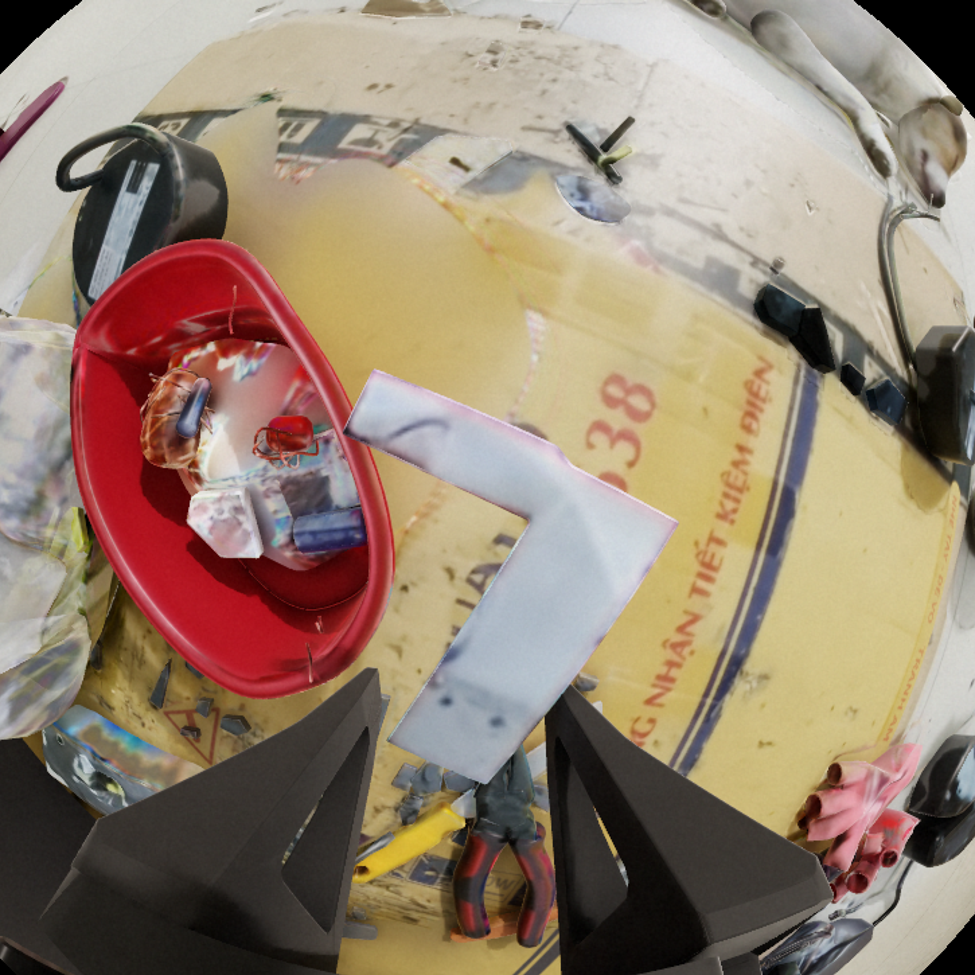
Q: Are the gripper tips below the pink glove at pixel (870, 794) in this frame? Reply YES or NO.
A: NO.
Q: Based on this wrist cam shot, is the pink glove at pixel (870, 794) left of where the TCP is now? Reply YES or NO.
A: NO
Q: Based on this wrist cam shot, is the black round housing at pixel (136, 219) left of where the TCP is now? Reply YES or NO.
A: YES
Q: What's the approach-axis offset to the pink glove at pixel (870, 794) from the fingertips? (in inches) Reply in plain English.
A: To be level with the pink glove at pixel (870, 794), the gripper must still advance 1.4 in.
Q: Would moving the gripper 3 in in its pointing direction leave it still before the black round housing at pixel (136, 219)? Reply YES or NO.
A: YES
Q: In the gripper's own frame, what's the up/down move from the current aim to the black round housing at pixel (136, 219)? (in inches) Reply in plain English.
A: Looking through the wrist camera, the vertical separation between the gripper's forward line and the black round housing at pixel (136, 219) is 6.9 in up.
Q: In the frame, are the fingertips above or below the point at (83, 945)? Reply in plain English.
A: In the frame, the fingertips are above the point at (83, 945).
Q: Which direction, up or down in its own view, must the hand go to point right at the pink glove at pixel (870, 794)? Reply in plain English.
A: To point right at the pink glove at pixel (870, 794), the image-frame shift for the gripper is down.
